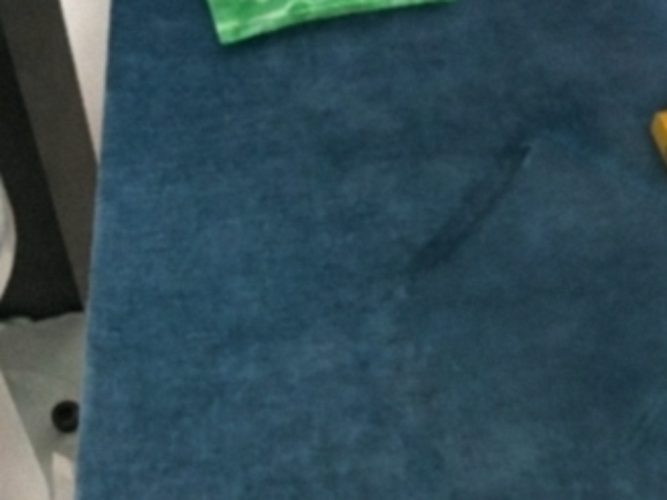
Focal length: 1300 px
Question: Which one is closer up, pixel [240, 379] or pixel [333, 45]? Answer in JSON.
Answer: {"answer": "pixel [240, 379]"}

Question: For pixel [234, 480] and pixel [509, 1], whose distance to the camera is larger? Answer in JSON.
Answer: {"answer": "pixel [509, 1]"}

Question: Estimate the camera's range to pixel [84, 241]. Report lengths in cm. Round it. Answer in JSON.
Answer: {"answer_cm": 115}

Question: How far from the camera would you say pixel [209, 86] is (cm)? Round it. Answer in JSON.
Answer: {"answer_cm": 51}

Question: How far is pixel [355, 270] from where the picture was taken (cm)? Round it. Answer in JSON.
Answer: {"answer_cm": 46}

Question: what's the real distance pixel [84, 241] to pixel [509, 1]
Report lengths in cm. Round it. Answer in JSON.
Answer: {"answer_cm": 69}

